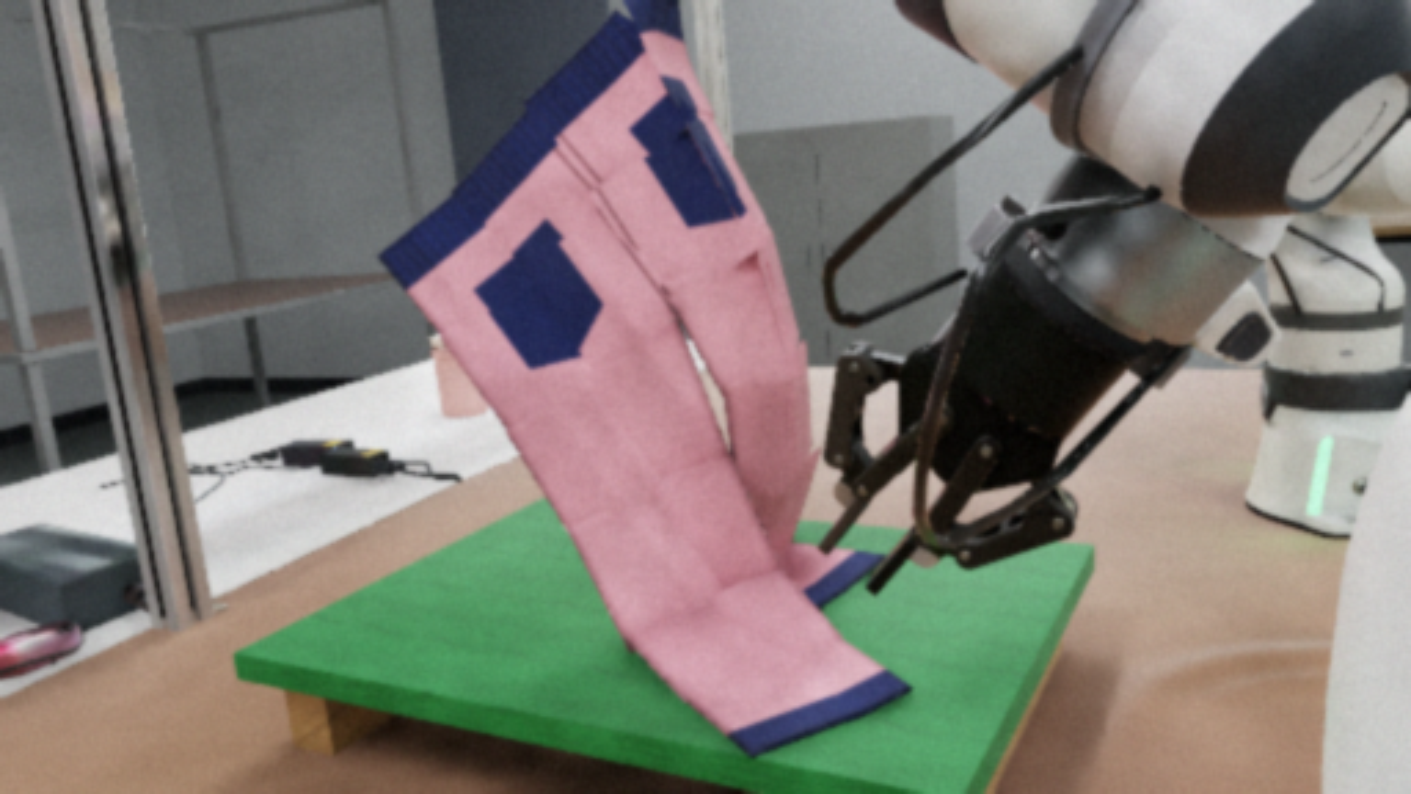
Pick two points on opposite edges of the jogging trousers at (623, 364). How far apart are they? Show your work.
Real span ≈ 42.9 cm
Endpoints: (522, 113), (778, 746)
Span in pixels = √((778 - 522)² + (746 - 113)²) = 683 px
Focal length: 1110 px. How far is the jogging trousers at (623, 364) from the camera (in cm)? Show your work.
Distance = focal length × real span / span in pixels = 1110 × 42.9 / 683 = 69.7 cm
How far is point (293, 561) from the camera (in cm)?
121.1
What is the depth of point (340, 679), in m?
0.724
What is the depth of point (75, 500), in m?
1.549
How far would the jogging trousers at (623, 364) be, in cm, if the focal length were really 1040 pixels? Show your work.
Distance = focal length × real span / span in pixels = 1040 × 42.9 / 683 = 65.3 cm
